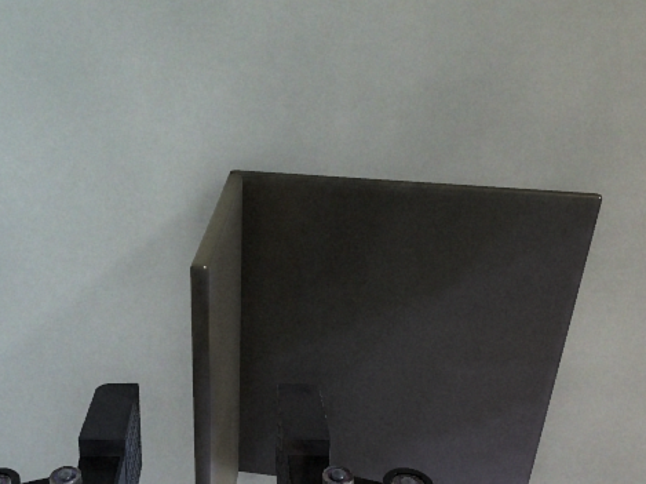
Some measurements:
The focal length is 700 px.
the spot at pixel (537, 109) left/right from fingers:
2 inches right
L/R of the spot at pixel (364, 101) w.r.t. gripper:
right
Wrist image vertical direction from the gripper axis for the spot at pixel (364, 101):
up
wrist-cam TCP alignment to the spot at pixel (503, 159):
2 inches right, 2 inches up
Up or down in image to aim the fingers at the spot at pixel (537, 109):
up
